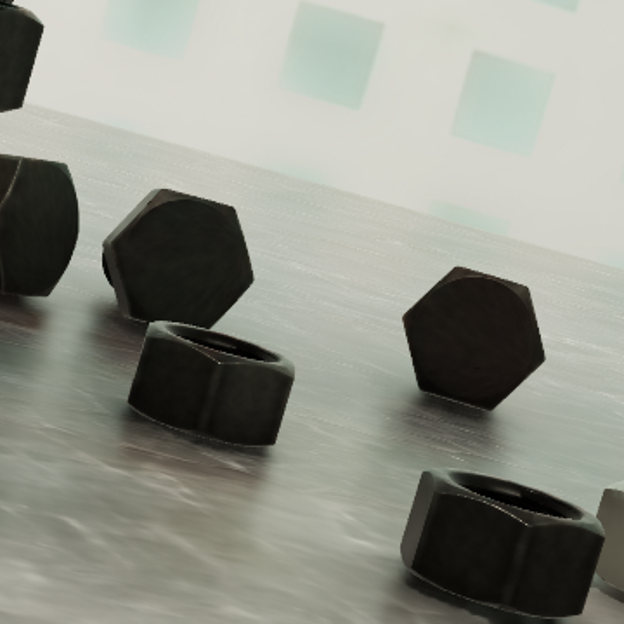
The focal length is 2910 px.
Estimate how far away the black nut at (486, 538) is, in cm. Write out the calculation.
Actual size ≈ 2.3 cm
Endpoints: (409, 516), (594, 571)
Size in the image = √((594 − 409)² + (571 − 516)²) = 193 px
Distance from the camera = focal length × actual size / size in the image = 2910 × 2.3 / 193 = 34.7 cm
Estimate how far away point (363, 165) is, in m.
0.947
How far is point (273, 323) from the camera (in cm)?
53.4
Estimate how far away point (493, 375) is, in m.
0.489
